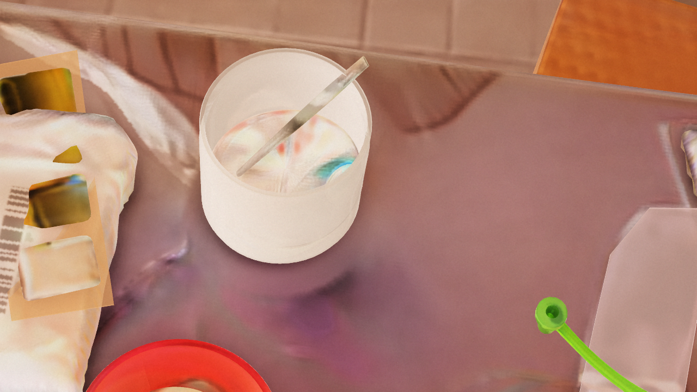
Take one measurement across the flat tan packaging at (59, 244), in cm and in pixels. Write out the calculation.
Physical size ≈ 4.5 cm
Edge pixels: (20, 251), (103, 238)
Size in pixels = √((103 - 20)² + (251 - 238)²) = 84 px
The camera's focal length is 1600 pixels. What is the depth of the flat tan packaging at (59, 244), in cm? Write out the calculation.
Depth = focal length × physical size / size in pixels = 1600 × 4.5 / 84 = 85.7 cm
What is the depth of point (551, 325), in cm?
75.0
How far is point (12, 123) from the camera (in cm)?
89.3
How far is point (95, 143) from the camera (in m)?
0.892
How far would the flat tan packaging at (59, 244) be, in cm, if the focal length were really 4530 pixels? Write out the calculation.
Depth = focal length × physical size / size in pixels = 4530 × 4.5 / 84 = 242.7 cm
